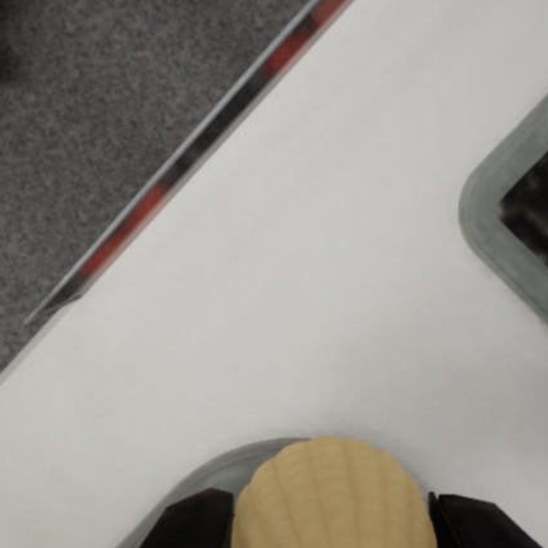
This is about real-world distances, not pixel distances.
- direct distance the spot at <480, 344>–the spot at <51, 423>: 4 inches
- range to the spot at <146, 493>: 6 inches
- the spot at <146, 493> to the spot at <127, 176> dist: 26 inches
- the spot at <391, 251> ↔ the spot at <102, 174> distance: 27 inches
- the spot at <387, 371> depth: 6 inches
